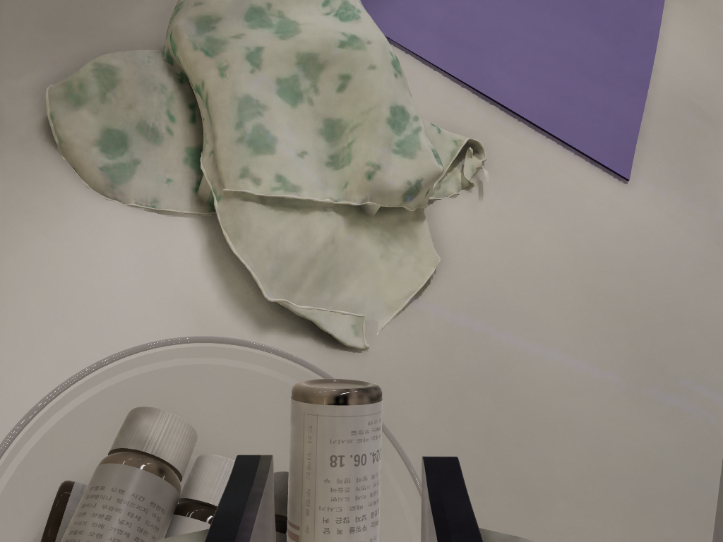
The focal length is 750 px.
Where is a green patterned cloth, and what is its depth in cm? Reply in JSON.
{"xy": [299, 121], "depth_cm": 31.4}
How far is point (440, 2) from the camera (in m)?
0.456
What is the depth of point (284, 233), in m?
0.297
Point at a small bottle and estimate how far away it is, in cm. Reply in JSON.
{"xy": [325, 452], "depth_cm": 18.2}
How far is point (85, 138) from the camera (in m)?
0.299
